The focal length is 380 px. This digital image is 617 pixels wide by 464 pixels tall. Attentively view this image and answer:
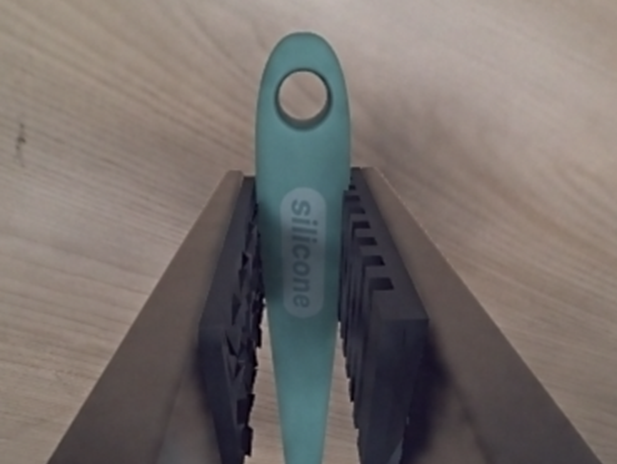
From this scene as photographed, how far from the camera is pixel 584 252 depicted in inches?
6.34

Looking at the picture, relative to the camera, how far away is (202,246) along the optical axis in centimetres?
4.2

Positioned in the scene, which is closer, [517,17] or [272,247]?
[272,247]

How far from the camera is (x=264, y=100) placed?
0.168 ft

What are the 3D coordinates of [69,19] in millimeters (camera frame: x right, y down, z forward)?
(-71, -63, 111)

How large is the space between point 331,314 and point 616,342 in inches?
7.56

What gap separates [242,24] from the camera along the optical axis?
11.4 cm

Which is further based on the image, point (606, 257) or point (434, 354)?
point (606, 257)

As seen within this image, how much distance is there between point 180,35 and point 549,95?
120 millimetres

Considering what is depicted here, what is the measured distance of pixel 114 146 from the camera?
5.09 inches

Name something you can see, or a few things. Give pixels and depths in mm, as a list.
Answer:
- teal handled basting brush [312, 167]: 55 mm

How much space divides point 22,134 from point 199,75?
65 mm

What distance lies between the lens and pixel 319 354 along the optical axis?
0.072 meters

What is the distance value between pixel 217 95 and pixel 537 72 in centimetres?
10.4

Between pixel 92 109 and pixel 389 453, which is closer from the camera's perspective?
pixel 389 453

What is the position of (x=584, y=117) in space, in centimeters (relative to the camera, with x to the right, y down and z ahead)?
(9.4, -3.9, 13.4)

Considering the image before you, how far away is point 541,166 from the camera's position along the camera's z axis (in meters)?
0.141

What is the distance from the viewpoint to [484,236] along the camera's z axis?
0.508ft
